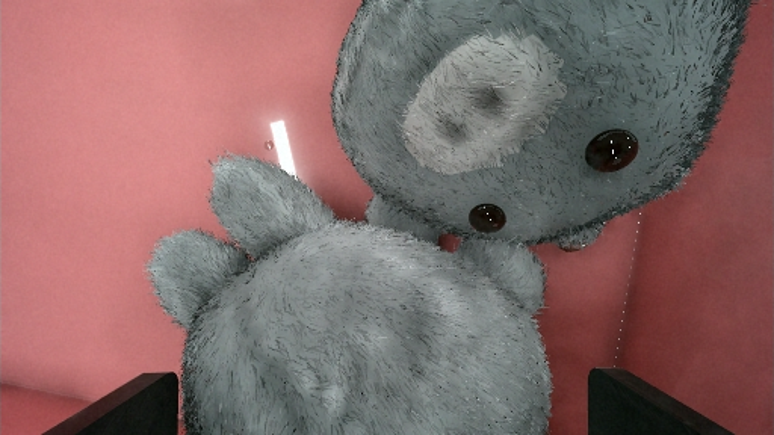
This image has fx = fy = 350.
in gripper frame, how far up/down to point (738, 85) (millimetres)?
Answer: 84 mm up
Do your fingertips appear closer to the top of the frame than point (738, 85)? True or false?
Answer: false
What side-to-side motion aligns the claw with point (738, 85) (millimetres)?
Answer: 113 mm to the right
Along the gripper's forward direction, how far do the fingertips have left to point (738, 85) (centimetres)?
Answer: 2.2 cm
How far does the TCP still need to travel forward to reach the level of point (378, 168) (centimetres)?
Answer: 0.7 cm
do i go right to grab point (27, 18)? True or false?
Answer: false
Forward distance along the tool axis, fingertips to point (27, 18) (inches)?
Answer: 2.0 in
